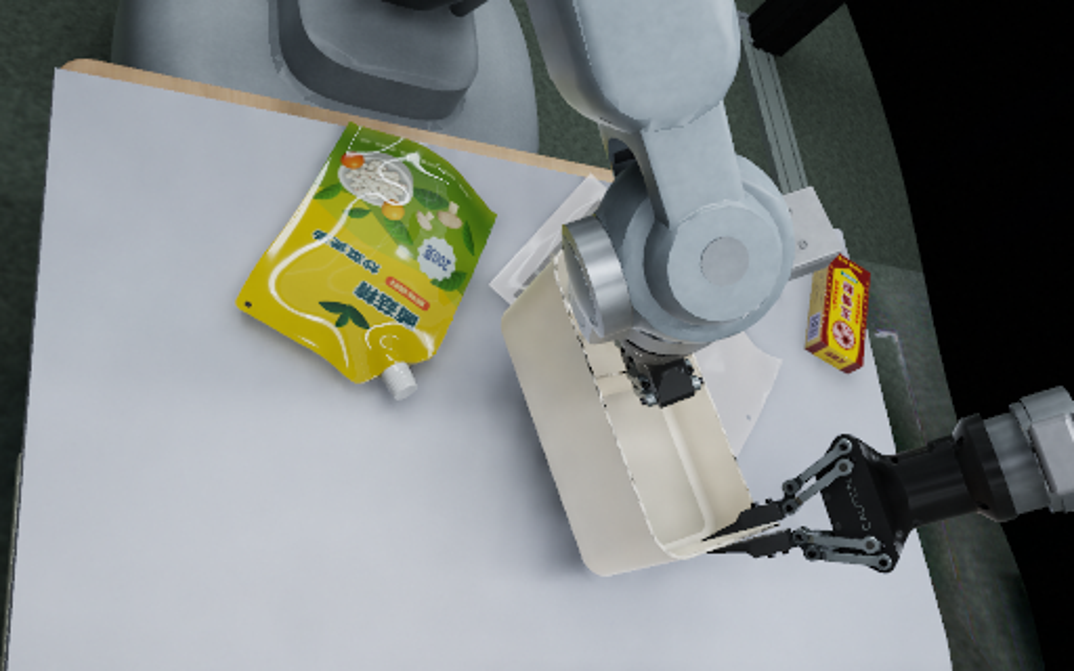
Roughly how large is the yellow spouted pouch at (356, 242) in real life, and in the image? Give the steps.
Physical size ≈ 14.5 cm
Endpoints: (298, 205), (457, 307)
Size in pixels = √((457 - 298)² + (307 - 205)²) = 189 px
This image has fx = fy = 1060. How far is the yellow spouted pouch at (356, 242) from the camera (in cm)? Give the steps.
Distance from the camera = focal length · physical size / size in pixels = 1060 · 14.5 / 189 = 81.3 cm
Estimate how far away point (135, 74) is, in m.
0.81
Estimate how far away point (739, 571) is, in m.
0.91
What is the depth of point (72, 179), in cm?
73.7
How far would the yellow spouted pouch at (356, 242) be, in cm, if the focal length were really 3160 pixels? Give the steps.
Distance from the camera = focal length · physical size / size in pixels = 3160 · 14.5 / 189 = 242.4 cm
